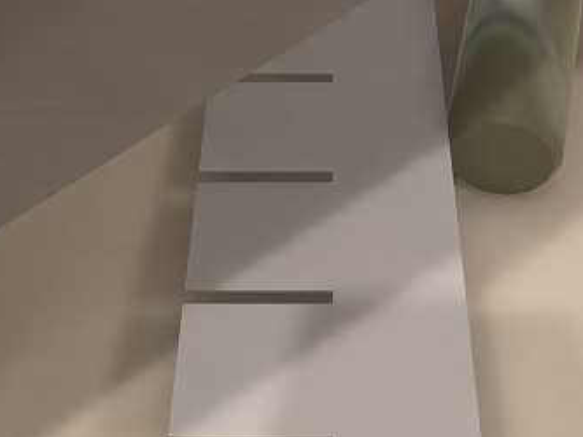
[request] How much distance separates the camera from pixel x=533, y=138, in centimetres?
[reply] Around 15.6 centimetres.
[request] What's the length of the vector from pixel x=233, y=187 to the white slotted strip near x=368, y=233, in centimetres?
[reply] Around 1.7 centimetres.
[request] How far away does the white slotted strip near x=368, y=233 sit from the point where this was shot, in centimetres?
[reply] Around 14.5 centimetres.
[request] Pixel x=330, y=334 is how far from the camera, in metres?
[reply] Around 0.134 metres.
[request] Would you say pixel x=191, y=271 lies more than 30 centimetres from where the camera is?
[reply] No.
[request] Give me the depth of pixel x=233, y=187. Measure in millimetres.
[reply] Around 151 millimetres.
